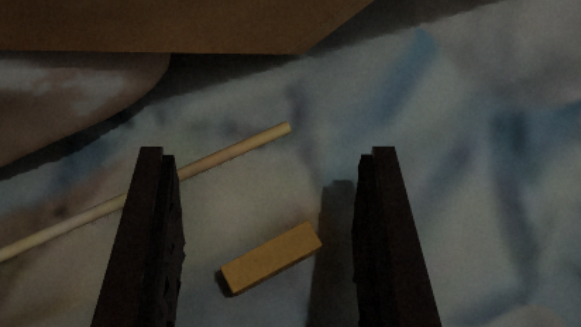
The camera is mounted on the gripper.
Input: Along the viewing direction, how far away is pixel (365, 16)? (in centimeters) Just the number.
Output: 17.8
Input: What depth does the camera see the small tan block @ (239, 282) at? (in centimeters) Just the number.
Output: 15.4
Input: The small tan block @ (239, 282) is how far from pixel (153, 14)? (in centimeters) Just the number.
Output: 5.5
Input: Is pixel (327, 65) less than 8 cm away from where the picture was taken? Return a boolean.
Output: false
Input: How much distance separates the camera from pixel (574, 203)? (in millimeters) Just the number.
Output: 170
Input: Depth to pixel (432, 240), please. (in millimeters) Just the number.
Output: 167
